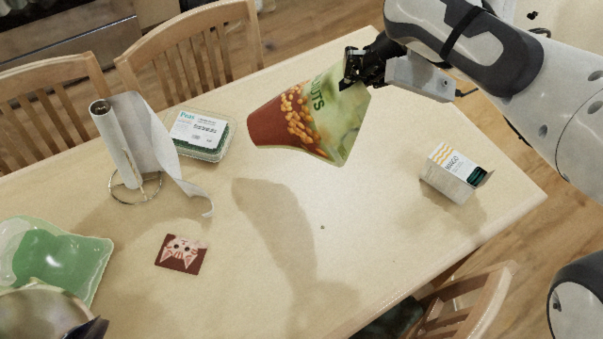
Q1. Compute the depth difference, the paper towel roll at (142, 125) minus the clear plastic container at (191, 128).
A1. -0.17 m

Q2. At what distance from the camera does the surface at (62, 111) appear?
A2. 2.17 m

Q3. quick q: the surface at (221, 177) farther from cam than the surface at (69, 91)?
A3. no

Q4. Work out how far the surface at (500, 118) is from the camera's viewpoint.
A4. 2.34 m

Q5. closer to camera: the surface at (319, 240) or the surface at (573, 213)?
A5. the surface at (319, 240)

